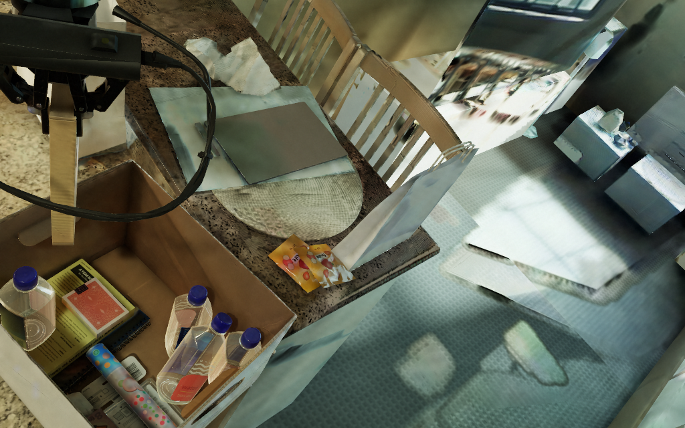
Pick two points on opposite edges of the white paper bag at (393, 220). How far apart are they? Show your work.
Real size ≈ 35.2 cm
Edges: (344, 264), (475, 148)
Apparent size = √((475 − 344)² + (264 − 148)²) = 175 px
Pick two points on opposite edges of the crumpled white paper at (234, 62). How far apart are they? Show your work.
Real size ≈ 14.2 cm
Edges: (214, 80), (256, 45)
Apparent size = √((256 − 214)² + (80 − 45)²) = 55 px
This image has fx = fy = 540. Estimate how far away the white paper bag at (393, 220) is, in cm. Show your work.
Distance = focal length × real size ÷ apparent size = 540 × 35.2 ÷ 175 = 108.6 cm
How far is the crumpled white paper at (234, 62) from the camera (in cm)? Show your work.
Distance = focal length × real size ÷ apparent size = 540 × 14.2 ÷ 55 = 139.4 cm
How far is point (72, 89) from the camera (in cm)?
54.7
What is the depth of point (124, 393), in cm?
87.6
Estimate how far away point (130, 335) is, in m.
0.972
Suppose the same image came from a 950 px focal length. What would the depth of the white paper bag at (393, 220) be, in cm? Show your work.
Distance = focal length × real size ÷ apparent size = 950 × 35.2 ÷ 175 = 191.1 cm
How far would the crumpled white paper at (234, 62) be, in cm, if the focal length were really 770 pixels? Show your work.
Distance = focal length × real size ÷ apparent size = 770 × 14.2 ÷ 55 = 198.8 cm
